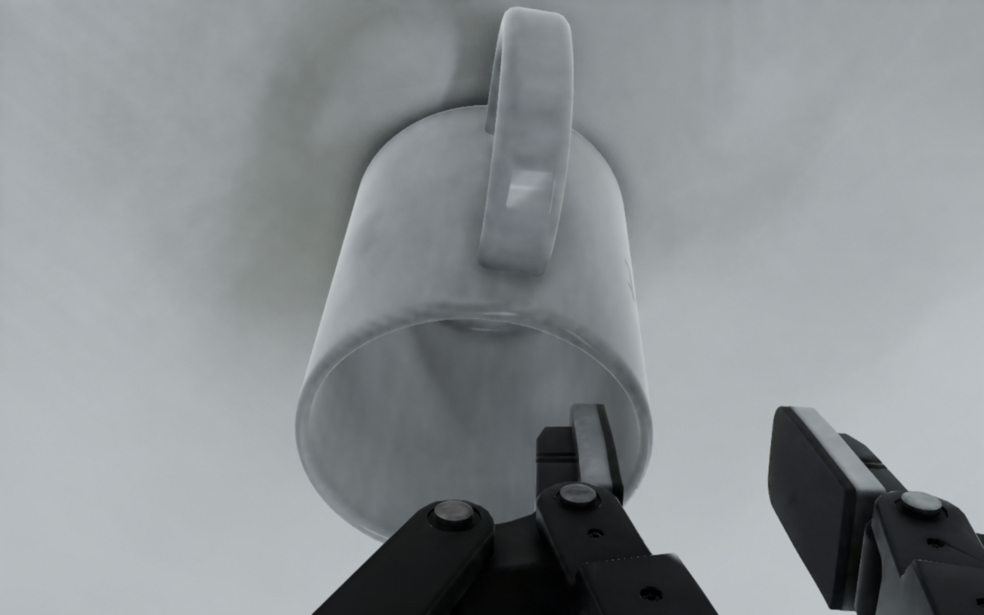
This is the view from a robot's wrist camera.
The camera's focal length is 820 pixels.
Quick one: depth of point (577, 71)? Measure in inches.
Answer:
8.9
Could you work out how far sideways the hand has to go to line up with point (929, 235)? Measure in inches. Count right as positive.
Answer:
3.7
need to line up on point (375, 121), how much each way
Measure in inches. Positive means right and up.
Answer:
(-3.0, 2.3)
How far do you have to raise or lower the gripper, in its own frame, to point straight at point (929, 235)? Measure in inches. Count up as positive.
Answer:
0.9
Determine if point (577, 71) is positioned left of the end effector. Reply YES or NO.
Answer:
YES
